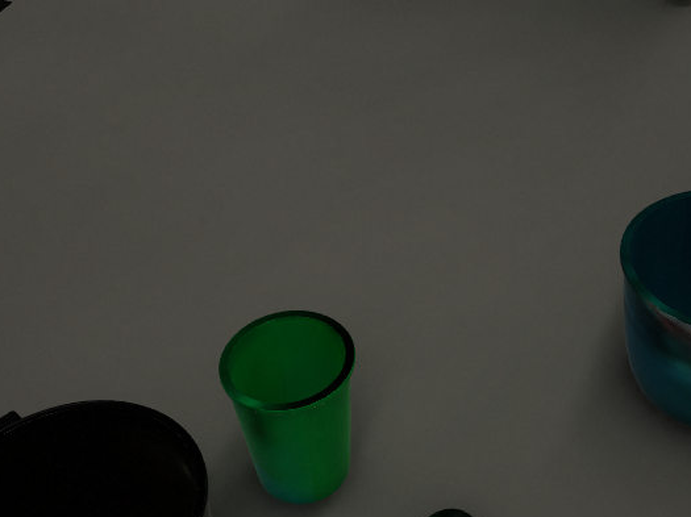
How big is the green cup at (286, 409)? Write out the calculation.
Real span ≈ 9.2 cm
Edges: (286, 310), (286, 502)
Span in the image = 502 - 310 = 192 px
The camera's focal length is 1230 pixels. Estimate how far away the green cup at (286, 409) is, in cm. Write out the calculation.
Distance = focal length * real span / span in the image = 1230 * 9.2 / 192 = 58.9 cm
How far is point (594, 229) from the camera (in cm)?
71.7
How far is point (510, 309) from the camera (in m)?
0.672
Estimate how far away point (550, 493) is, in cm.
57.7
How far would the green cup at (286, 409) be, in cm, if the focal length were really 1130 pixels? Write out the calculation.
Distance = focal length * real span / span in the image = 1130 * 9.2 / 192 = 54.1 cm
